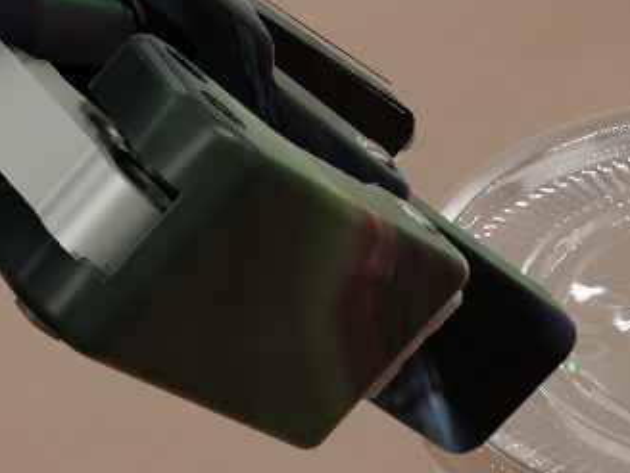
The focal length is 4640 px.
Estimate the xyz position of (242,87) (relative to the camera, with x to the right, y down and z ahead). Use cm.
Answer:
(-0.8, -1.6, 50.1)

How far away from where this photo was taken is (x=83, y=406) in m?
0.863

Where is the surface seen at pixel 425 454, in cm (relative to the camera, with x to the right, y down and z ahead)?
(2.0, 4.0, 85.0)

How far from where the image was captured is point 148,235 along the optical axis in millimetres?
454

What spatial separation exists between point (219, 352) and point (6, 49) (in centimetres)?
3.8

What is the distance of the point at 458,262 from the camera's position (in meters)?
0.495

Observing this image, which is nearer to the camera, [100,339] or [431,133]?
[100,339]

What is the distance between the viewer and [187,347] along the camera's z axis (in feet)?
1.536

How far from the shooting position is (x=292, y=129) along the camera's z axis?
505 mm

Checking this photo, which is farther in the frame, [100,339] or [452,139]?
[452,139]

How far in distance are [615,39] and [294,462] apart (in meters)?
0.154

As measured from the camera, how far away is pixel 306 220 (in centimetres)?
46.6

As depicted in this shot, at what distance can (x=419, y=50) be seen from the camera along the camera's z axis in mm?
958

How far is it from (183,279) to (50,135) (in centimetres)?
1.9

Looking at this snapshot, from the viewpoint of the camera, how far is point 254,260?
465 mm

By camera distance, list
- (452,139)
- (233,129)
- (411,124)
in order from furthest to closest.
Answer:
(452,139) > (411,124) > (233,129)

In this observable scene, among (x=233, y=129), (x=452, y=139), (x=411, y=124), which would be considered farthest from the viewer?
(x=452, y=139)

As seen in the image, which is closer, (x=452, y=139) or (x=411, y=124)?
(x=411, y=124)

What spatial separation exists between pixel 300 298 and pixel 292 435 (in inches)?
0.95

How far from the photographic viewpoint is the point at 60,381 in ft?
2.851

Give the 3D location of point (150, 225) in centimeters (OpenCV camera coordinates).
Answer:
(-1.6, -0.1, 45.6)

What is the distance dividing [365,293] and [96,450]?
372 millimetres

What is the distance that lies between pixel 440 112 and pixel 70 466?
13.3cm
